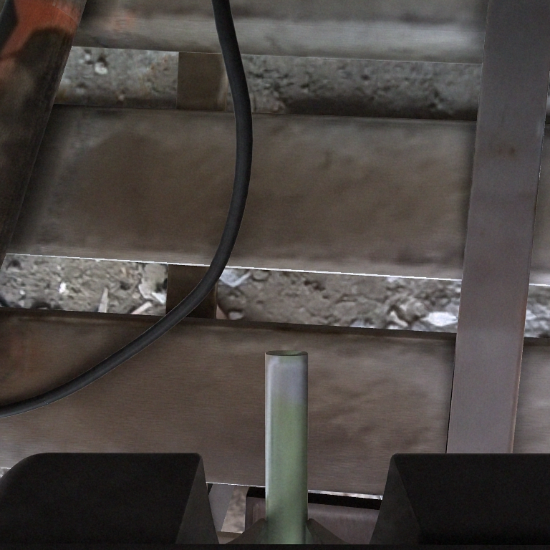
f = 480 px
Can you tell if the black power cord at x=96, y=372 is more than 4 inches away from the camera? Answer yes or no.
yes
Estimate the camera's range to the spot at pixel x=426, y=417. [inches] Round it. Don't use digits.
eight inches
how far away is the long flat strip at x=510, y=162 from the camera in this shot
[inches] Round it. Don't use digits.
eight inches
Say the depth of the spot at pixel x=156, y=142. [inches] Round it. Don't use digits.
eight inches
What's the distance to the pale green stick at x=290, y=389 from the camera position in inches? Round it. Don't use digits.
five inches
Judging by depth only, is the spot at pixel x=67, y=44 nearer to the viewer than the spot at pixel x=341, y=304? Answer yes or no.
yes
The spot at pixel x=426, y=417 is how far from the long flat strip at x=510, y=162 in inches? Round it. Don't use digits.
four inches
